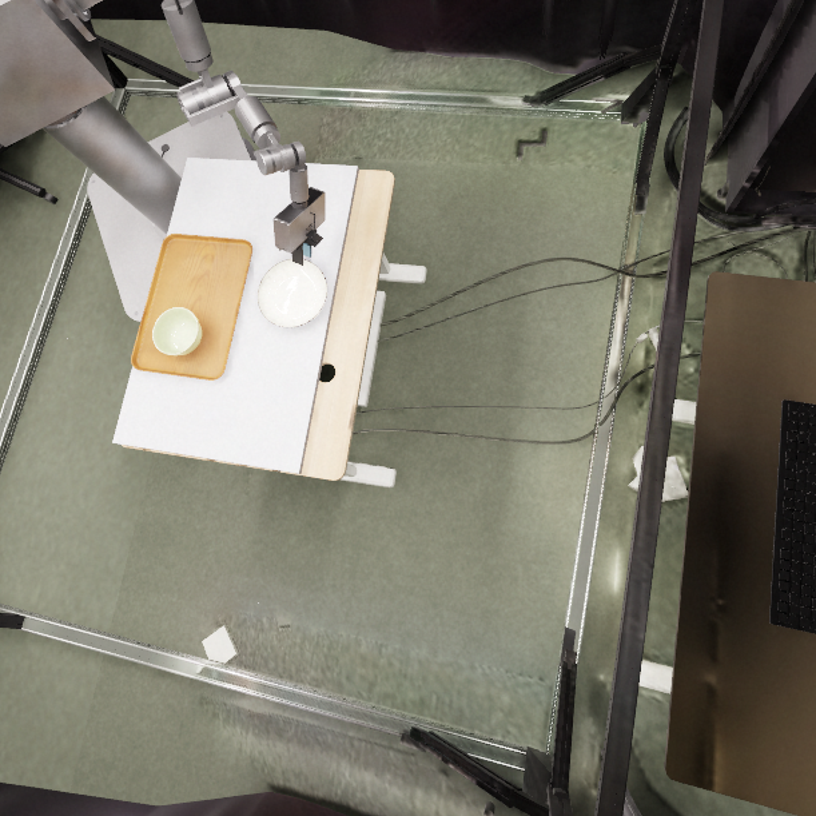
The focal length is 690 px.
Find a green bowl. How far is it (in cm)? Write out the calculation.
Location: (184, 331)
Edges: (176, 307), (176, 354)
Span in the image = 354 − 307 = 47 px
Actual span ≈ 12.0 cm
Distance = focal length × actual span ÷ span in the image = 690 × 12.0 ÷ 47 = 176.2 cm
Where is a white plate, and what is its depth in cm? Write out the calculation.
Location: (299, 297)
Edges: (257, 293), (326, 293)
Span in the image = 326 − 257 = 69 px
Actual span ≈ 17.7 cm
Distance = focal length × actual span ÷ span in the image = 690 × 17.7 ÷ 69 = 177.0 cm
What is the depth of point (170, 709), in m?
2.13
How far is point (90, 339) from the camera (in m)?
2.57
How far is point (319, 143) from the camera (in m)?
2.62
